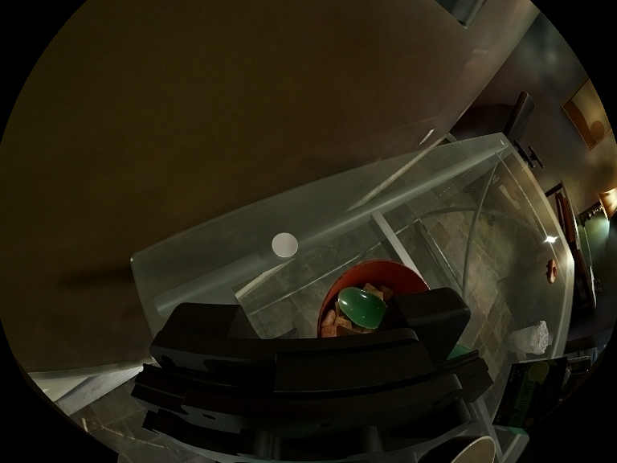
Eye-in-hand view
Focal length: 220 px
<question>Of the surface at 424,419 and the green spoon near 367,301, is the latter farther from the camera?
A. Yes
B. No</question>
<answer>A</answer>
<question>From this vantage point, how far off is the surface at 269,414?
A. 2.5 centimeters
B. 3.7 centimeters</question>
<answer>A</answer>
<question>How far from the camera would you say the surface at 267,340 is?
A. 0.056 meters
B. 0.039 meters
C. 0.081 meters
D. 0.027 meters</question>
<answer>B</answer>
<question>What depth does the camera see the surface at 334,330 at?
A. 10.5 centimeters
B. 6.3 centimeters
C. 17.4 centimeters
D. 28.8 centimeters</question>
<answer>C</answer>
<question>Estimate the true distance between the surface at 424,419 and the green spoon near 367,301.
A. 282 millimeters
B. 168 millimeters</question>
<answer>B</answer>
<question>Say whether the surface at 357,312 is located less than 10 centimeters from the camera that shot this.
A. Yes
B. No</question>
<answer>B</answer>
